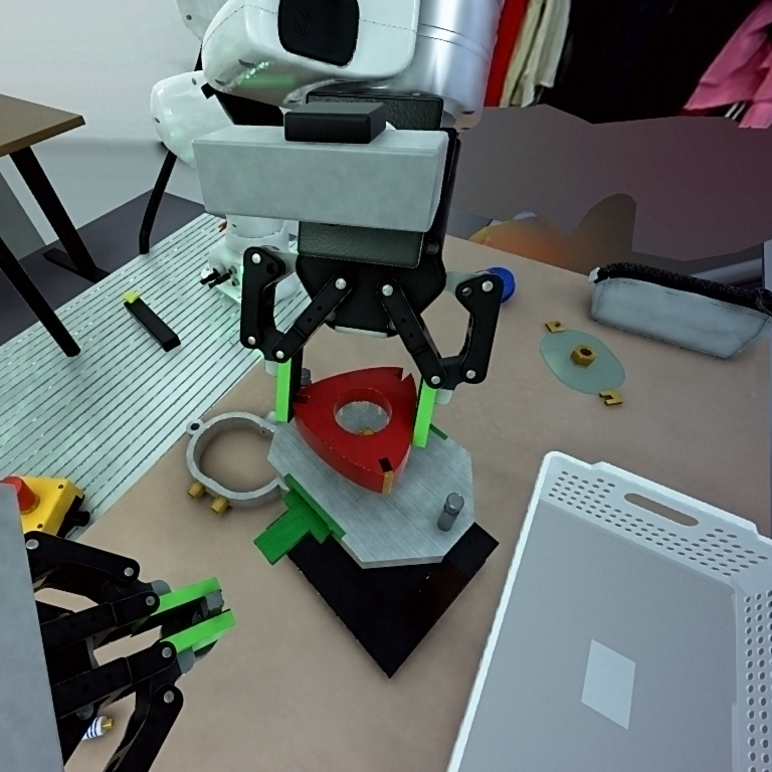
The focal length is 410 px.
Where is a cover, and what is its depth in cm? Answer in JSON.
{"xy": [589, 357], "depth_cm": 56.4}
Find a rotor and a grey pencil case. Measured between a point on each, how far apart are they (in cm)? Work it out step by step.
Rotor: pixel (390, 448), depth ~ 24.1 cm
Grey pencil case: pixel (643, 298), depth ~ 58.8 cm
Offset across the image ~ 43.7 cm
Depth offset = 58.8 - 24.1 = 34.7 cm
Total distance = sqrt(offset across the image**2 + depth offset**2) = sqrt(43.7**2 + 34.7**2) = 55.8 cm
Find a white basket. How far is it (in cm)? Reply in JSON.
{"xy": [606, 597], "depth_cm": 39.1}
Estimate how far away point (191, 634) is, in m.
0.221
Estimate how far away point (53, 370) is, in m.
0.768
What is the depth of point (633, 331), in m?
0.614
